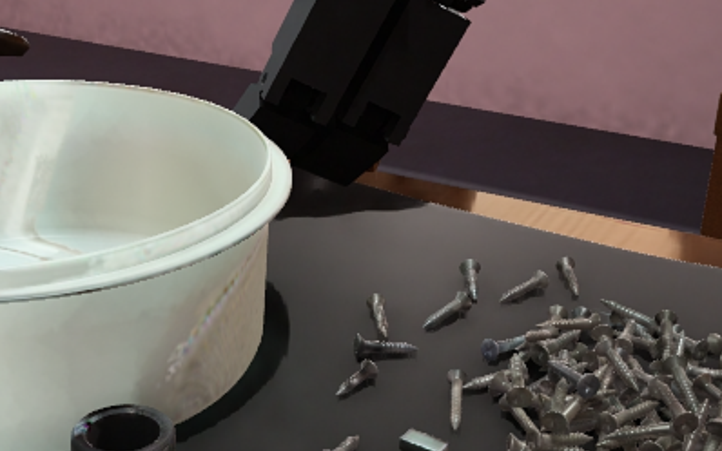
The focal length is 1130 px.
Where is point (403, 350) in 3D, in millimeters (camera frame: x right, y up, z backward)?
(12, -35, -320)

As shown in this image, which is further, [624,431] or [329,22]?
[329,22]

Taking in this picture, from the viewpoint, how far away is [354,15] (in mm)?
375

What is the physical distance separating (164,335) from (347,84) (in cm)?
14.7

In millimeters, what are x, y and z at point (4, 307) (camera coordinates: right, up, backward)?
(-78, -18, -243)

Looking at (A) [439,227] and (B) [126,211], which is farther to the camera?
(A) [439,227]

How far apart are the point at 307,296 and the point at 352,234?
0.166 feet

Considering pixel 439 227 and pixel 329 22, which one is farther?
pixel 439 227

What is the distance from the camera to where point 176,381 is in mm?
276

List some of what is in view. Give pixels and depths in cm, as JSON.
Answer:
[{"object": "white bowl", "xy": [144, 285], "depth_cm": 25.7}]

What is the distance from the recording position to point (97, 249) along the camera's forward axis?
371mm

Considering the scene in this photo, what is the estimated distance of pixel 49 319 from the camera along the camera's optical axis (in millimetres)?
248

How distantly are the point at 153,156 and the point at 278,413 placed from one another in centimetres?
11.2

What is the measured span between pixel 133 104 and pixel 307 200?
0.289ft

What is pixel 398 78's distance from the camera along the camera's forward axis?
1.291 ft

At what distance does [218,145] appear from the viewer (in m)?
0.35

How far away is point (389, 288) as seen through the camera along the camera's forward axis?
361mm

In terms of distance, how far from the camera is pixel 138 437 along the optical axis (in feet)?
0.87
